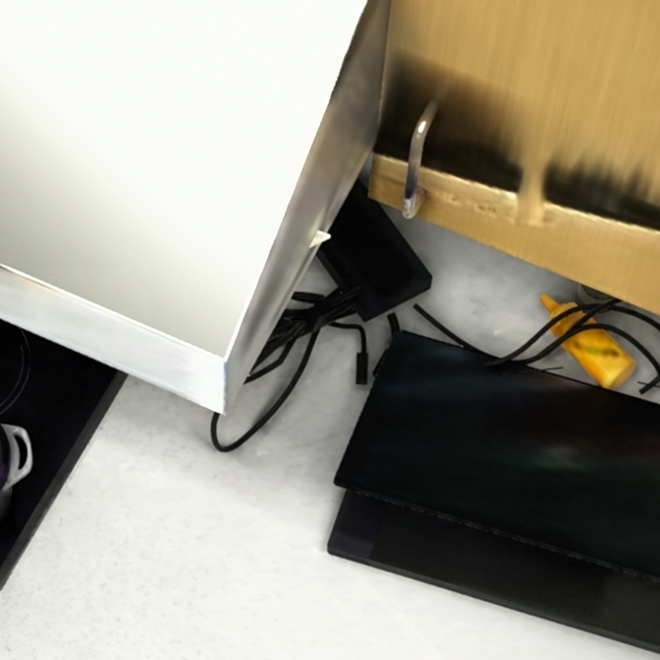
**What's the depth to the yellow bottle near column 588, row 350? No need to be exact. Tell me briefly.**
Roughly 2.1 m.

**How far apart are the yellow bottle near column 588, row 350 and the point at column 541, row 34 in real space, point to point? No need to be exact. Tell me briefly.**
About 0.7 m, straight-line.

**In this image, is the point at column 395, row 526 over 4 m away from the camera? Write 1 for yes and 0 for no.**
0

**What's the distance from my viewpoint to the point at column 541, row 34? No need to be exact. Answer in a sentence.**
Its depth is about 1.4 m.

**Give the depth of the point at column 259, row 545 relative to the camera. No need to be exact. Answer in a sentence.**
The depth is 2.0 m.

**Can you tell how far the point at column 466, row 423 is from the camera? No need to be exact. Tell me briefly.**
Roughly 2.0 m.

